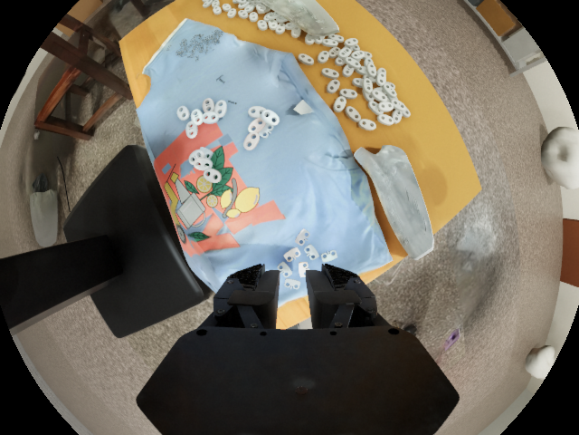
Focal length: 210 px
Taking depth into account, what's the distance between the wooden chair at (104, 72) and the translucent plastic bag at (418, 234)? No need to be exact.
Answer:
113 cm.
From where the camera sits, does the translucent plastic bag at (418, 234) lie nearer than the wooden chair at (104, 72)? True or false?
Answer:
True.
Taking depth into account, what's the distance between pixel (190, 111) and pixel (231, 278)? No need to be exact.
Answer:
21 cm.
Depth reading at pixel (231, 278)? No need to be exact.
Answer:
15 cm.
